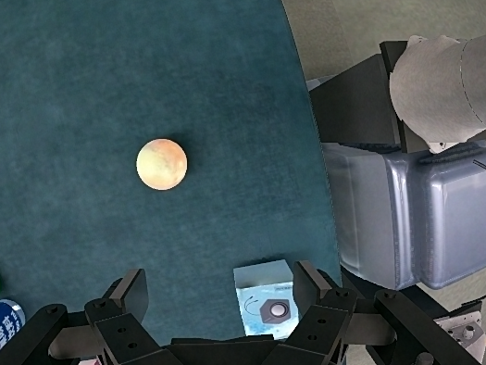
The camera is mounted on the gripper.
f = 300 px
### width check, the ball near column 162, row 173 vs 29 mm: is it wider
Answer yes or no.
Yes

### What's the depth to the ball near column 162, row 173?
13.7 in

